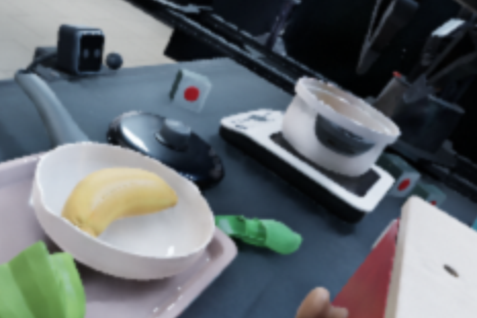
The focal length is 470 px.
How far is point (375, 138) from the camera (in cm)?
44.3
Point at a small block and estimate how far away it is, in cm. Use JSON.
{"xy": [189, 83], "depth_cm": 53.0}
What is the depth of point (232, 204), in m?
0.41
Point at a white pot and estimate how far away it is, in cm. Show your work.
Position in the image: (363, 136)
Edge pixels: (288, 106), (380, 152)
Apparent size = √((380 - 288)² + (152 - 106)²) = 103 px
Physical size ≈ 10.3 cm
Depth = focal length · physical size / apparent size = 470 · 10.3 / 103 = 47.0 cm
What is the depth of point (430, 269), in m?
0.19
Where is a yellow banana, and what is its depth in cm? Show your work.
Position in the image: (91, 197)
Edge pixels: (104, 168), (123, 217)
Apparent size = √((123 - 104)² + (217 - 168)²) = 53 px
Physical size ≈ 3.3 cm
Depth = focal length · physical size / apparent size = 470 · 3.3 / 53 = 29.3 cm
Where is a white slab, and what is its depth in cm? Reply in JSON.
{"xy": [355, 202], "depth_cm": 43.5}
